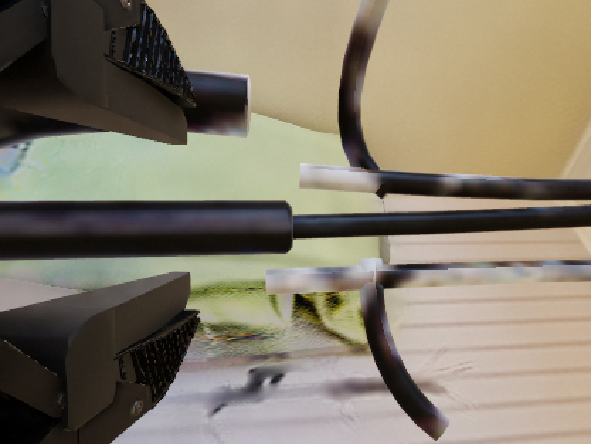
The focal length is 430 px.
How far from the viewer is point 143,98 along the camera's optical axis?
0.150 metres

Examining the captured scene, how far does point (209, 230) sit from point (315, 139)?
1770 mm

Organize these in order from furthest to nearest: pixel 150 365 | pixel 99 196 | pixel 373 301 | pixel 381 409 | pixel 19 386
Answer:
1. pixel 381 409
2. pixel 99 196
3. pixel 373 301
4. pixel 150 365
5. pixel 19 386

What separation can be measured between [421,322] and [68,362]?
1.867m

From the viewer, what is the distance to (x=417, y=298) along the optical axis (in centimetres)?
192.3

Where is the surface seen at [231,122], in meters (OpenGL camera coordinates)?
(-0.038, 0.062, -0.283)

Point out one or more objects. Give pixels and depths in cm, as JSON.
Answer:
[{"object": "black metal coat rack", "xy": [87, 226], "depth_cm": 25.4}]

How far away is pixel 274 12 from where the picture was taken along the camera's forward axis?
1775 millimetres

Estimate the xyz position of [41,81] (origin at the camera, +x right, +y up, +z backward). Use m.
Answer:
(-0.058, 0.033, -0.112)

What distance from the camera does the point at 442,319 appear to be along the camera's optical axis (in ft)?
6.026

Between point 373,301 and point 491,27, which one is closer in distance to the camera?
point 373,301

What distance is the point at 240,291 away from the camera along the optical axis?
1437 millimetres

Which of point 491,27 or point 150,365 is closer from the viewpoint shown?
point 150,365

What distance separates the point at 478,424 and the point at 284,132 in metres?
1.417

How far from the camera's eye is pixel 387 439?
58.20 inches

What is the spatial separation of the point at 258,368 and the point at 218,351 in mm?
186

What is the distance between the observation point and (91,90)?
12.0cm

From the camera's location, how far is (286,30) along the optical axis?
182.2cm
